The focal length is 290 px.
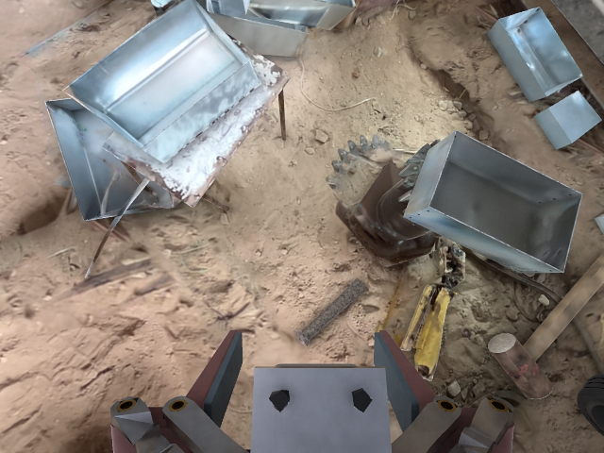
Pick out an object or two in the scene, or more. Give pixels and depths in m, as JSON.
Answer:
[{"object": "wooden handled hammer", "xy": [510, 353], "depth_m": 0.450}, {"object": "small worn stand", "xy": [209, 156], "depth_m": 0.342}, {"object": "open metal box", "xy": [478, 177], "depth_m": 0.346}, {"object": "silver box", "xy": [159, 79], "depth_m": 0.338}]

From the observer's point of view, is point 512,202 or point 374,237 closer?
point 512,202

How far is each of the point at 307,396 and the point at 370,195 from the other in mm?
440

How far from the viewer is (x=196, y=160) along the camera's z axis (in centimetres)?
33.9

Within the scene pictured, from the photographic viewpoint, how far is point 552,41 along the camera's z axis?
57.8 centimetres

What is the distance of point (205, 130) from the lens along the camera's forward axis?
0.344m

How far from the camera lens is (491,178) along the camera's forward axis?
342 mm

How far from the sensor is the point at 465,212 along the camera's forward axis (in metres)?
0.336

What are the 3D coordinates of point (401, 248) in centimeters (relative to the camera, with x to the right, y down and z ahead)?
(15.9, 3.5, 47.1)

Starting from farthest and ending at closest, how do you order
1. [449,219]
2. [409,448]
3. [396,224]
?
1. [396,224]
2. [449,219]
3. [409,448]

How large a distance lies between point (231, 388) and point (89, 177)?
16.82 inches

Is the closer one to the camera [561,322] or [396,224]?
[396,224]

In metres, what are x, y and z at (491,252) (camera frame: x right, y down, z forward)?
(0.202, 0.028, 0.314)

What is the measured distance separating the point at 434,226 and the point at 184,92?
0.320 m

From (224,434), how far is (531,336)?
0.573 meters

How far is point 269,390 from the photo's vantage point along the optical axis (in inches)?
2.34

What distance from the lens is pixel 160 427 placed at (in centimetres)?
10.1

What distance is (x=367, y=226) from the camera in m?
0.469
